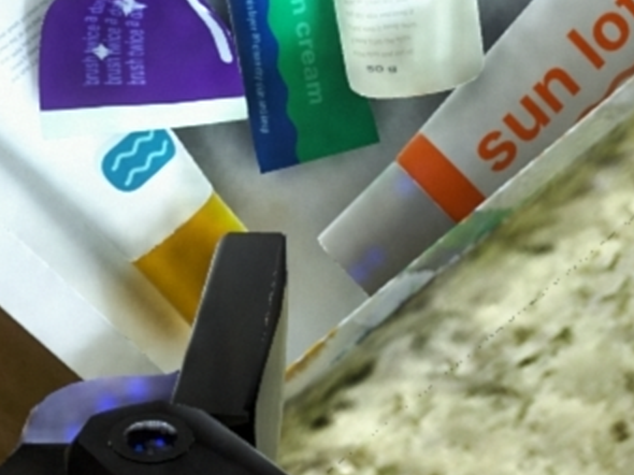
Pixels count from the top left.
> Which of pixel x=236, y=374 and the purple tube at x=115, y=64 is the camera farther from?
The purple tube at x=115, y=64.
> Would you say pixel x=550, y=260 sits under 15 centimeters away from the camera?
No.
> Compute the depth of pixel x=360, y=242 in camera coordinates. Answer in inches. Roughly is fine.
15 inches.
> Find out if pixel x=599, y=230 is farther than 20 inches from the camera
No.
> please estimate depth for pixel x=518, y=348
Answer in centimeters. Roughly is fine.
30 centimeters.
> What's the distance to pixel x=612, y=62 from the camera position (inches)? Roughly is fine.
15 inches.
